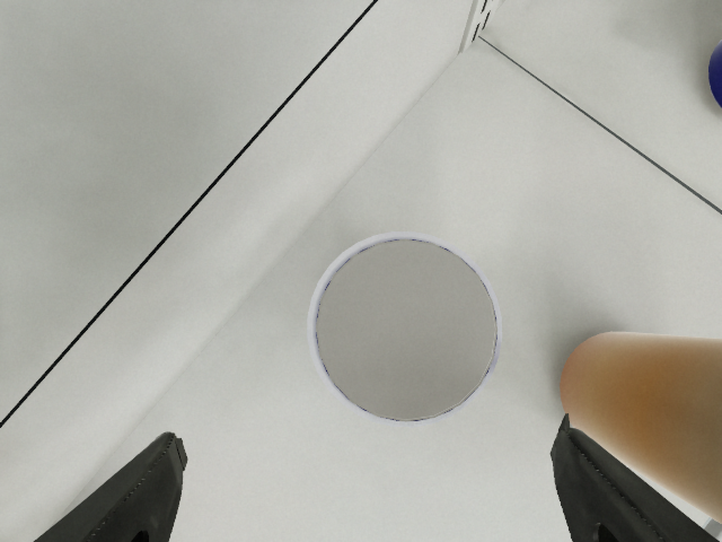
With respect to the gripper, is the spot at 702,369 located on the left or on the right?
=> right
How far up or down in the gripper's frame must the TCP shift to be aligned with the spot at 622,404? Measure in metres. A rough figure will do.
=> down 0.04
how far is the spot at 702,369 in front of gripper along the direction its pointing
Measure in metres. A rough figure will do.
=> 0.04
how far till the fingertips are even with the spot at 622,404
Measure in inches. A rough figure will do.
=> 2
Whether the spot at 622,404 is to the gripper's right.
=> yes
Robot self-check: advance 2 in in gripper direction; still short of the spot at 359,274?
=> no
